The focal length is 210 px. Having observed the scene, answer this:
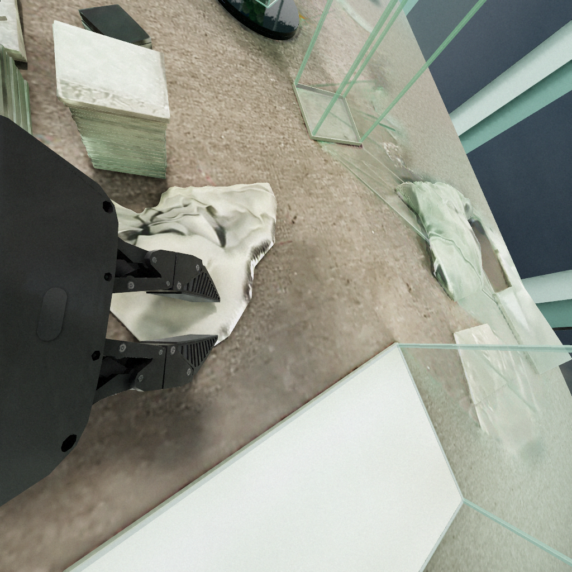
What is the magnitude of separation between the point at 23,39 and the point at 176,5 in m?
0.220

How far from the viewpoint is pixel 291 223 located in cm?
31.7

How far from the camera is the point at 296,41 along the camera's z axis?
425 mm

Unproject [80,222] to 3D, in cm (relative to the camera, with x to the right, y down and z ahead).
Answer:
(-5.8, -1.8, 6.0)

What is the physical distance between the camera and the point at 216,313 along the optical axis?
0.218 meters

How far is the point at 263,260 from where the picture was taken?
0.284 m

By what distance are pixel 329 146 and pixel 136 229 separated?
0.358m

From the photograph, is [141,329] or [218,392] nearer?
[141,329]

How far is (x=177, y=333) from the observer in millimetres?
200

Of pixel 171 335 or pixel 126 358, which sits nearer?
pixel 126 358

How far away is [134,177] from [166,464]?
298mm

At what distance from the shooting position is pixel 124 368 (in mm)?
101

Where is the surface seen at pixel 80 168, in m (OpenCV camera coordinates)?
(-0.215, -0.122, 0.221)

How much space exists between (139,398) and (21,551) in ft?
0.360

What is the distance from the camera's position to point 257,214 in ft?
0.904

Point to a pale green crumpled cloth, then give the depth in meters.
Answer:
(444, 235), 0.436 meters

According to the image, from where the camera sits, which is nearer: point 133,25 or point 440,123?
point 133,25

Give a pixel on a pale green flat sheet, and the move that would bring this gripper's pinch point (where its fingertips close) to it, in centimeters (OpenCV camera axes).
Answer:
[527,333], offset (67.1, 8.6, 32.3)

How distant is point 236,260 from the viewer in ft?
0.778
